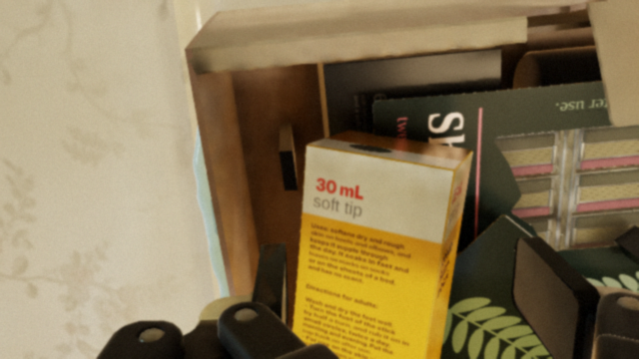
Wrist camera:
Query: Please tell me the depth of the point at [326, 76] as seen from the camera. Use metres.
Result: 0.212 metres, roughly.
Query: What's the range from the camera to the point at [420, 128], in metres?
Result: Its depth is about 0.208 metres.
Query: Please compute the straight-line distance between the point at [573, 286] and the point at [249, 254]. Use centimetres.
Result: Best guess: 14.3 centimetres.
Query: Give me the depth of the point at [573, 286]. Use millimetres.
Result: It's roughly 128 millimetres from the lens.
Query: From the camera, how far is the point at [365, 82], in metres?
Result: Maybe 0.214 metres.
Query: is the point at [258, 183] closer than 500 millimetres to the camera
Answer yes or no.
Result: yes
